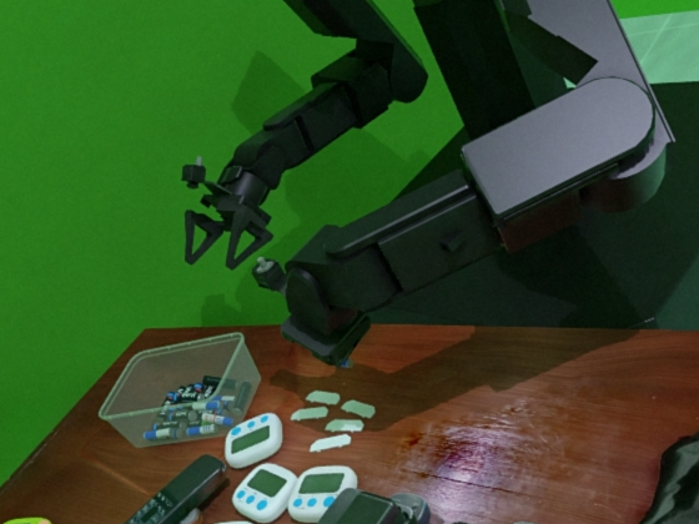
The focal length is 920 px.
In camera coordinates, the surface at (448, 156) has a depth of 1.68 m.
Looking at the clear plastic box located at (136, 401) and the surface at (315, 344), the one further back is the clear plastic box located at (136, 401).
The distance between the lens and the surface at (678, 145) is 1.38 m.
